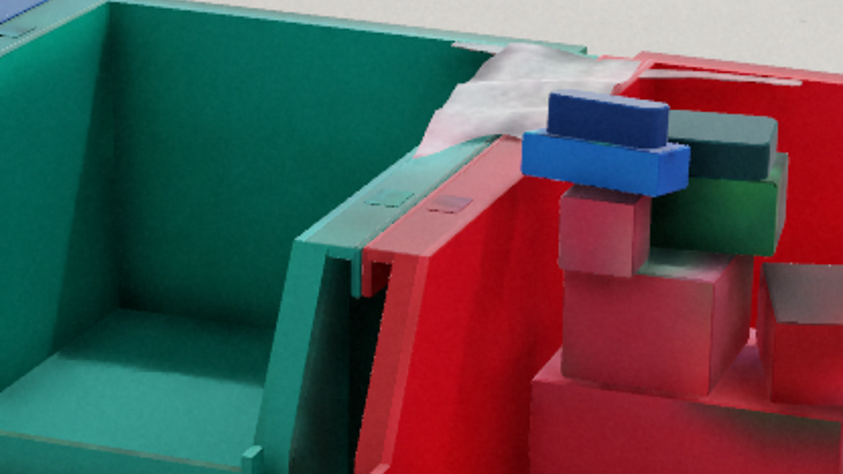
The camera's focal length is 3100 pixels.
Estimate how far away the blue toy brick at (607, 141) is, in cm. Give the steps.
Physical size ~ 2.9 cm
Edges: (531, 130), (690, 154)
Apparent size = sqrt((690 - 531)**2 + (154 - 130)**2) = 161 px
Distance from the camera = focal length * physical size / apparent size = 3100 * 2.9 / 161 = 55.8 cm
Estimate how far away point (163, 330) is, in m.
0.688
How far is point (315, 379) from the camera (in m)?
0.542
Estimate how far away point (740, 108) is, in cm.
64.1
